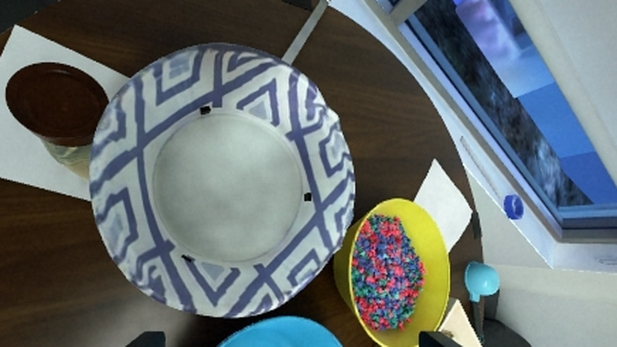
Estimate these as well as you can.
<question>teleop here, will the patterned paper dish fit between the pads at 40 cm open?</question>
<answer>Yes.</answer>
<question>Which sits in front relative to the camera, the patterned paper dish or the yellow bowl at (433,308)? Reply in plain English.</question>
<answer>The patterned paper dish and the yellow bowl at (433,308) differ in depth, and the closer of them is the patterned paper dish.</answer>
